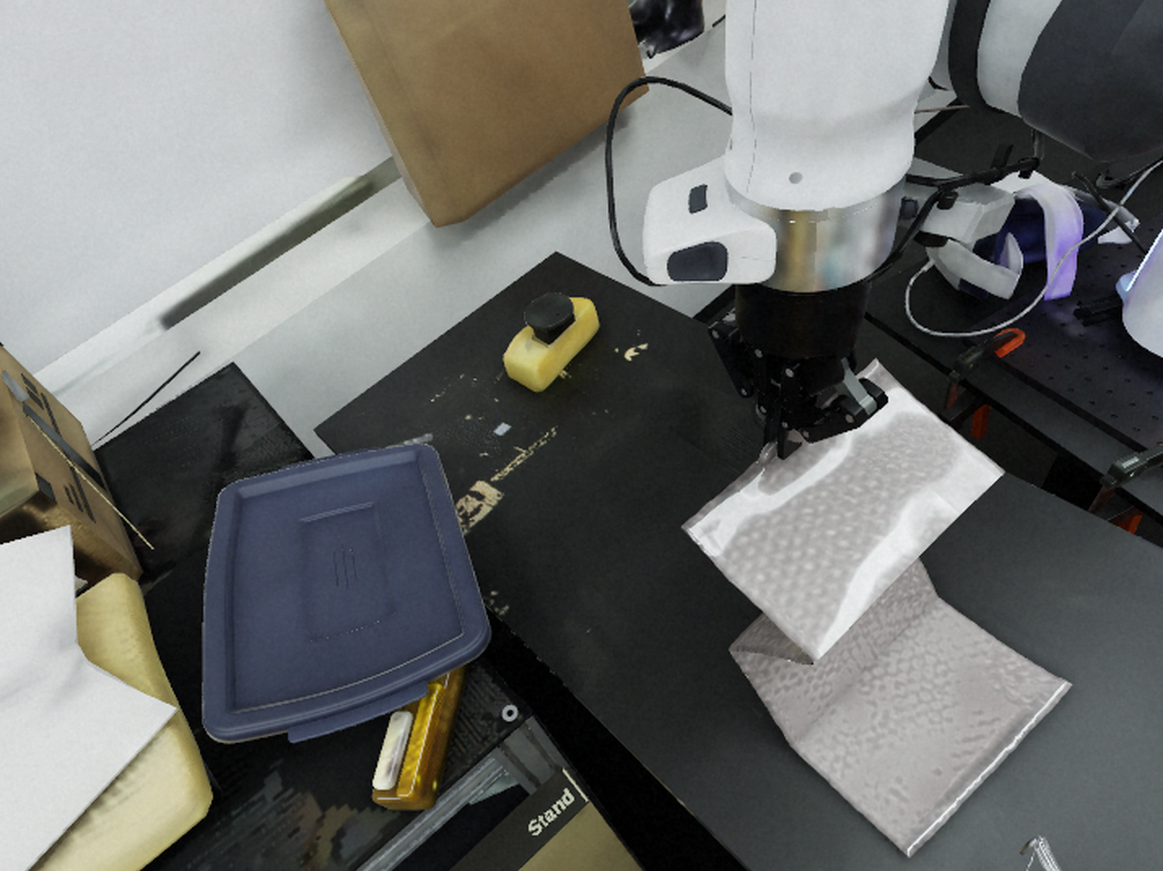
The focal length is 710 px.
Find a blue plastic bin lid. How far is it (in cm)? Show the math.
Position in the image: (361, 615)
Opposite edges: (203, 630), (468, 552)
Apparent size = sqrt((468 - 203)**2 + (630 - 552)**2) = 276 px
Real size ~ 26.1 cm
Depth = focal length * real size / apparent size = 710 * 26.1 / 276 = 67.1 cm
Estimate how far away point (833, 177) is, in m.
0.32
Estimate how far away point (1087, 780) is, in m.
0.59
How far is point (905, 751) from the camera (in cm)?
62.5
